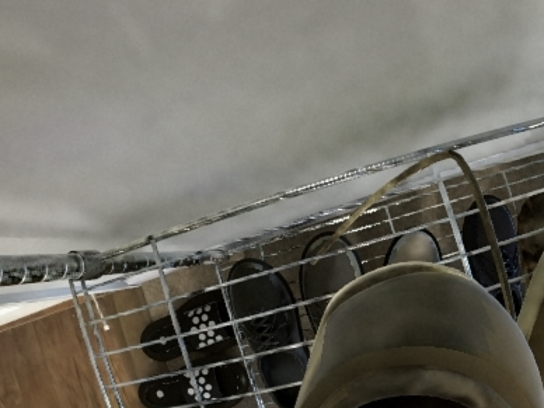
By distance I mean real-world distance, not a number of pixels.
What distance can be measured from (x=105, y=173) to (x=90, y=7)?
16.0 centimetres

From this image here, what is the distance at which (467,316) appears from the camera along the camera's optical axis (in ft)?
0.30

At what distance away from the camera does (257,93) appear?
228 millimetres

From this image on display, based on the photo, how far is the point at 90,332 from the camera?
976 millimetres

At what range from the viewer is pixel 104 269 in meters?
0.37

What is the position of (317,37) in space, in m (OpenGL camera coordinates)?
(0.021, 0.080, -0.186)

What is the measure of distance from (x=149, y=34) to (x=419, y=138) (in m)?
0.37

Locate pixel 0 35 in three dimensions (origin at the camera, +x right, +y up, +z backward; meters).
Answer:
(-0.089, 0.058, -0.110)

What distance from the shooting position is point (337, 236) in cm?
28.3

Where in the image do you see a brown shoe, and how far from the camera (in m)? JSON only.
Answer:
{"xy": [396, 386], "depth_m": 0.075}

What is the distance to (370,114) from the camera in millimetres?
321

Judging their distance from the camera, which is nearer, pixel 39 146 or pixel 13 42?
pixel 13 42

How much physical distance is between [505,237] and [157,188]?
55.9 cm

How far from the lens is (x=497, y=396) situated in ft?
0.24

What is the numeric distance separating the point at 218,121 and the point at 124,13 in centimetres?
12.3

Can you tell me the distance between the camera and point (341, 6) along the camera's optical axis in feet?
0.54

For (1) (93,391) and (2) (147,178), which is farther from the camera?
(1) (93,391)

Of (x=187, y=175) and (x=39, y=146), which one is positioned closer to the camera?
(x=39, y=146)
